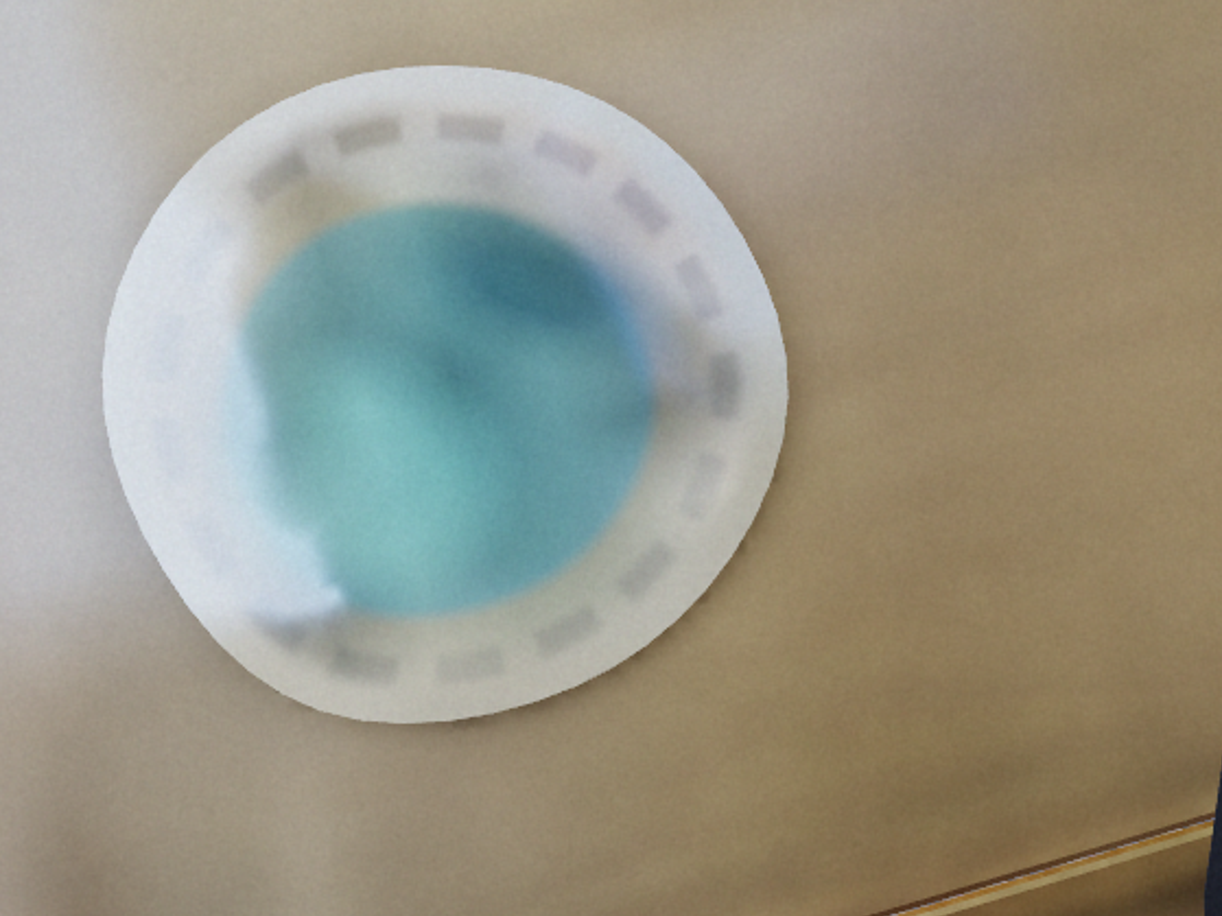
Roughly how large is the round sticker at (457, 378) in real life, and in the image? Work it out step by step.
True size ~ 6.3 cm
Edge pixels: (144, 535), (743, 236)
Size in pixels = sqrt((743 - 144)**2 + (535 - 236)**2) = 669 px
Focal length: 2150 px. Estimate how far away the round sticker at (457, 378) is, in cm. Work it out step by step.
Depth = focal length * true size / size in pixels = 2150 * 6.3 / 669 = 20.2 cm
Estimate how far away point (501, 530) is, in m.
0.201
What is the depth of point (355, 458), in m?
0.202
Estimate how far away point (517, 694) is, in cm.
20.0
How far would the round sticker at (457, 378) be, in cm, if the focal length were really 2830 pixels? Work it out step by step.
Depth = focal length * true size / size in pixels = 2830 * 6.3 / 669 = 26.7 cm
